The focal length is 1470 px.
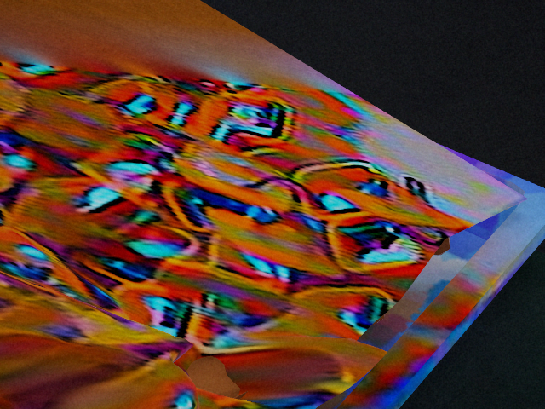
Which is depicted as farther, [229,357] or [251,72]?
[251,72]

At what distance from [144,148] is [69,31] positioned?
0.101m

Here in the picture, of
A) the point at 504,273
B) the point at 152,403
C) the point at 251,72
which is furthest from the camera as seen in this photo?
the point at 251,72

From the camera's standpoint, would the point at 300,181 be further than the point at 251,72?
No

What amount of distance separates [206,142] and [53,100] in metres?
0.073

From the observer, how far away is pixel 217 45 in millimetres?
635

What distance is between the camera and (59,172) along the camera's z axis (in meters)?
0.563

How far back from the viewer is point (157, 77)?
2.021ft

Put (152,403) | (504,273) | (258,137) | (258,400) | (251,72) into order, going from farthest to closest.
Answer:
(251,72)
(258,137)
(504,273)
(258,400)
(152,403)

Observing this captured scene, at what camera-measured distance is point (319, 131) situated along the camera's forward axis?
0.580 meters

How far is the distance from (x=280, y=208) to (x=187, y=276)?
4.7 centimetres

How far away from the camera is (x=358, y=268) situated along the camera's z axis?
0.512 m

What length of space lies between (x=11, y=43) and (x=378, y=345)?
22.1cm

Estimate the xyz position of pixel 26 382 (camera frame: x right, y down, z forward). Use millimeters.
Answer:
(-77, 56, 460)

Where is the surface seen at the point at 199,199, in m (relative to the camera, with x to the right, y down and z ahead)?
(-0.027, -0.002, 0.546)

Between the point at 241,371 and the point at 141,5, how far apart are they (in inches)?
9.36

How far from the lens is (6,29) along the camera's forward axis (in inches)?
25.68

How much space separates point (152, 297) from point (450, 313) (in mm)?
103

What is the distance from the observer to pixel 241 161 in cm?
56.5

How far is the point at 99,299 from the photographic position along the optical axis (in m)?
0.491

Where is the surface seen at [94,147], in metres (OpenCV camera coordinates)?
(-0.070, -0.022, 0.576)

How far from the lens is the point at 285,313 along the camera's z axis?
496 mm
